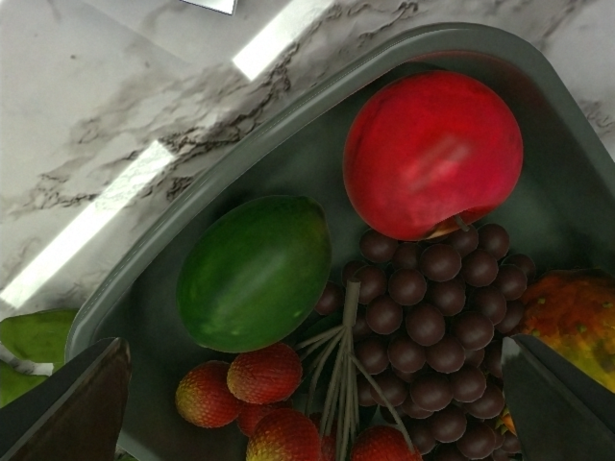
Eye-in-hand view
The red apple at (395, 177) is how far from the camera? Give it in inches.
It's roughly 7.2 inches from the lens.
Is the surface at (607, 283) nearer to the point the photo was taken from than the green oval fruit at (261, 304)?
No
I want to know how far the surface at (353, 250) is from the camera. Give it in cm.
27.2 centimeters from the camera.
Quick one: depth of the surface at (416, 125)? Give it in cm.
Looks like 17.9 centimeters.
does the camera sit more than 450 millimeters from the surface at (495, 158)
No
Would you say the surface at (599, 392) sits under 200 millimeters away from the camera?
Yes
